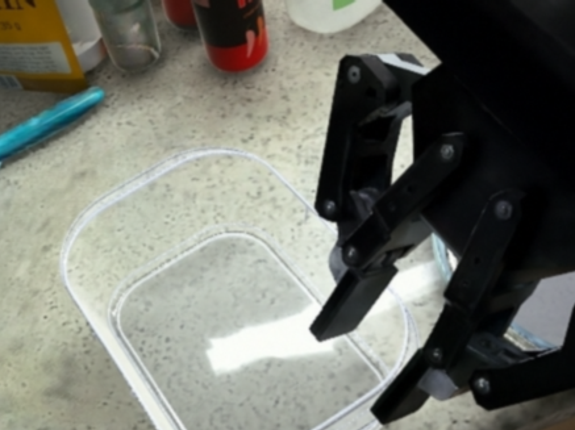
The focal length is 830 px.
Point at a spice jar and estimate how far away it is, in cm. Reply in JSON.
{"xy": [134, 41], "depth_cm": 58.6}
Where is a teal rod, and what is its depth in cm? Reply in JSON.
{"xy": [70, 108], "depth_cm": 58.6}
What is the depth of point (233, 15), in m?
0.54
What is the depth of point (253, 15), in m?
0.55
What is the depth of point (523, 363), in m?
0.25
